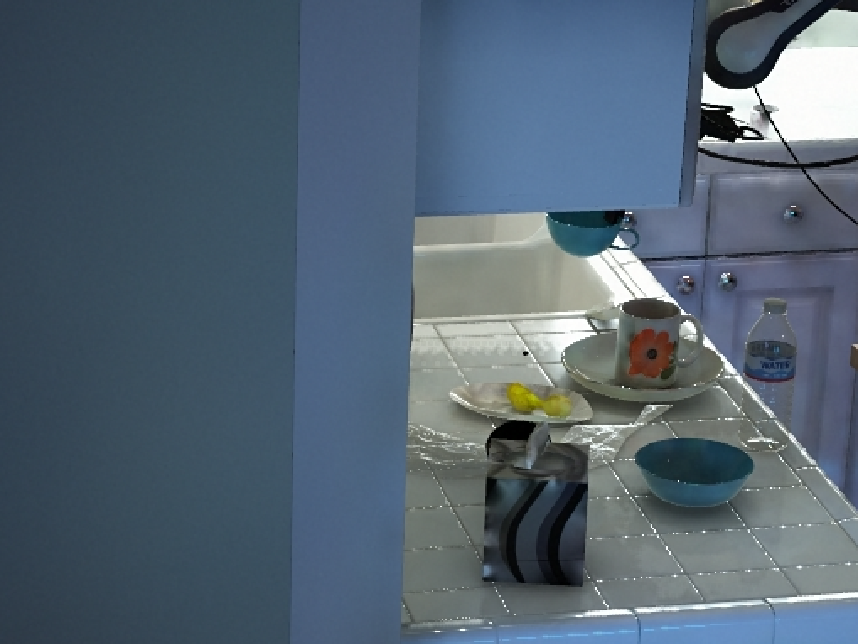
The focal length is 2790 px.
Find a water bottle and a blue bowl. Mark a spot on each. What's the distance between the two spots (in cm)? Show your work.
Water bottle: at (772, 418), depth ~ 350.2 cm
Blue bowl: at (675, 459), depth ~ 343.1 cm
Gap across the image ~ 13.6 cm
Depth gap = 350.2 - 343.1 = 7.1 cm
Total distance = sqrt(gap across the image**2 + depth gap**2) = sqrt(13.6**2 + 7.1**2) = 15.3 cm
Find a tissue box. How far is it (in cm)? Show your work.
Pixel: (525, 515)
Opposite edges: (485, 510), (586, 515)
Span in the image = sqrt((586 - 485)**2 + (515 - 510)**2) = 101 px
Physical span ~ 11.3 cm
Depth = focal length * physical span / span in the image = 2790 * 11.3 / 101 = 312.1 cm
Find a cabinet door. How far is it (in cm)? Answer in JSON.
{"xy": [698, 31], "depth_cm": 282.6}
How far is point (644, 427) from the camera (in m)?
3.586
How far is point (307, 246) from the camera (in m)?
2.757
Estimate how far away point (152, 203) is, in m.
2.703
